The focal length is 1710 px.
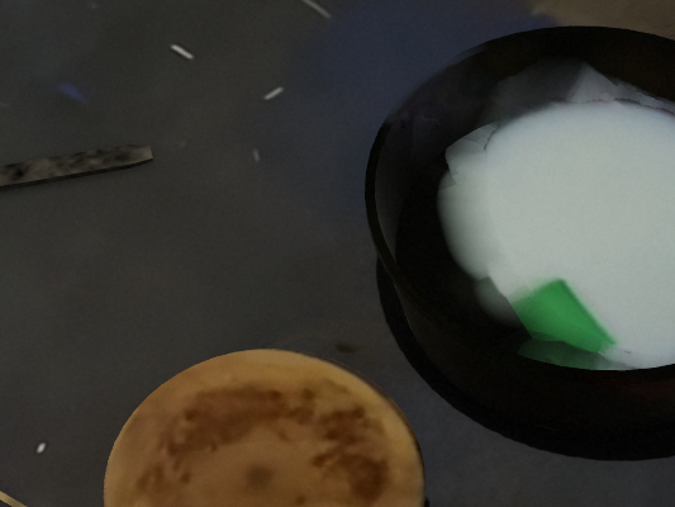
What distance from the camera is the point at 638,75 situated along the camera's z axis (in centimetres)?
146.5

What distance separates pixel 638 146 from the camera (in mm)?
1468

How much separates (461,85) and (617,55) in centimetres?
13.7

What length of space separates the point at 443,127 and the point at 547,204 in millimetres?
111

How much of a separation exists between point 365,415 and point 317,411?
0.036 m

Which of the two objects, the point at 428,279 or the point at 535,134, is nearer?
the point at 428,279

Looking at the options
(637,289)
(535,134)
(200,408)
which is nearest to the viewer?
(200,408)

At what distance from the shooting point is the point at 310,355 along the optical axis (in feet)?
4.263

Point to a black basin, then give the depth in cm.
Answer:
(513,221), 142.0 cm

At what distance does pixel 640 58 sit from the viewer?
145.5cm

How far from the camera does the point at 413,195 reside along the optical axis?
4.725ft

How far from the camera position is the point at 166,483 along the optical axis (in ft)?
4.077

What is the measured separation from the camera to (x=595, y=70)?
4.830 feet

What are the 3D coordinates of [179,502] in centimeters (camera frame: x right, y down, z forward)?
(-11.4, 17.9, 123.2)

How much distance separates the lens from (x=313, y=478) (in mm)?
1242

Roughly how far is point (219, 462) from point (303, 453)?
0.201 ft

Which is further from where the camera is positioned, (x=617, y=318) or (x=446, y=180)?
(x=446, y=180)

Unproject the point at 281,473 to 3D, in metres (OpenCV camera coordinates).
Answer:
(-0.040, 0.160, 1.245)
